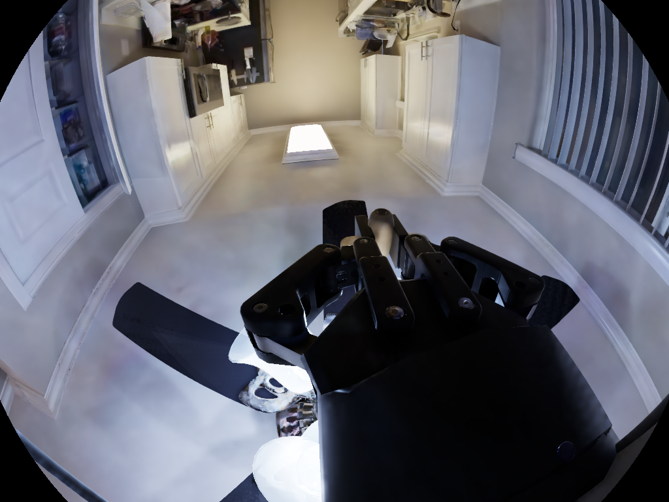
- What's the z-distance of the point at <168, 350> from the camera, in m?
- roughly 0.427 m
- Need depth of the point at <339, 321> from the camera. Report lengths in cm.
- roughly 8.2 cm
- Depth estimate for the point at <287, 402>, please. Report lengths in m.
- roughly 0.366 m
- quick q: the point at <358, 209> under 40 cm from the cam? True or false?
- false
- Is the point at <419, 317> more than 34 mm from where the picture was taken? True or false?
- true
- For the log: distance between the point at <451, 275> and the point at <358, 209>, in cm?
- roughly 71.7 cm
